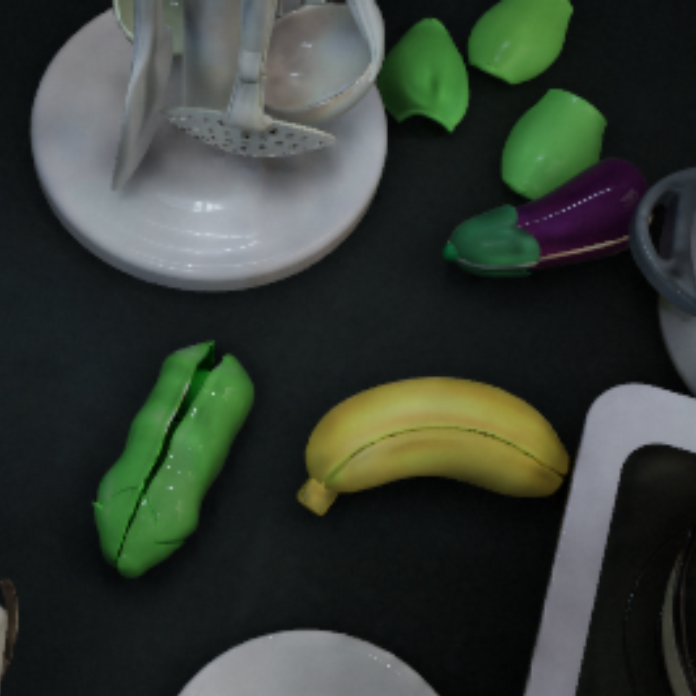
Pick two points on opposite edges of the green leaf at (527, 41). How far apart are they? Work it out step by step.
Actual span ~ 3.9 cm
Edges: (468, 41), (561, 41)
Apparent span = 561 - 468 = 93 px
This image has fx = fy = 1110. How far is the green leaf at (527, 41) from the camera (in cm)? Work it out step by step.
Depth = focal length * actual span / apparent span = 1110 * 3.9 / 93 = 46.5 cm
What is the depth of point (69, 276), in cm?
41.6
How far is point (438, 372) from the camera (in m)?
0.406
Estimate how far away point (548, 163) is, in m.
0.427
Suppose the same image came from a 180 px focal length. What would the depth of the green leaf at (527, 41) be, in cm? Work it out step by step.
Depth = focal length * actual span / apparent span = 180 * 3.9 / 93 = 7.5 cm
